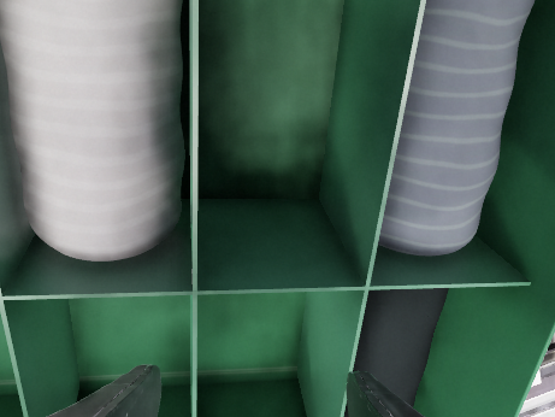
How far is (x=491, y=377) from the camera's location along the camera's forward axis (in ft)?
0.688

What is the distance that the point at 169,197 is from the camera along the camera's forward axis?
179mm

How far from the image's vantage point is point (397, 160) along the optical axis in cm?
17.9

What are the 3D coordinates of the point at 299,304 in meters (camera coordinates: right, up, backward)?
(0.011, -0.050, -0.264)

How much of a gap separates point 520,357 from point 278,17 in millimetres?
161

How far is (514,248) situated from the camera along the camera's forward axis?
195 millimetres

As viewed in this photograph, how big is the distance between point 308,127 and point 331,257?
0.202 feet

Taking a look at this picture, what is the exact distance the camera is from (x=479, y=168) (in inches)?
7.02

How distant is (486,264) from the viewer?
19.6cm

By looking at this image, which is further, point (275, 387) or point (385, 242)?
point (275, 387)

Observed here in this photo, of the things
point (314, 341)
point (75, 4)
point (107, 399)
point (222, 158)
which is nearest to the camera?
point (107, 399)

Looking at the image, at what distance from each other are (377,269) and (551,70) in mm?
90

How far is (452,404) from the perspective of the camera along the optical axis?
23.7 centimetres

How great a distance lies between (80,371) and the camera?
0.261 metres

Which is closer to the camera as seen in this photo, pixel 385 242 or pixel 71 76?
pixel 71 76

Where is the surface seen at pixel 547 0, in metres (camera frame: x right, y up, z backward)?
(0.091, 0.070, -0.175)

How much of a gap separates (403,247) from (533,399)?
21.6cm

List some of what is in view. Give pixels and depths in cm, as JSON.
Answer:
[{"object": "grey rolled cloth", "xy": [104, 19], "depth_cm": 13.8}]
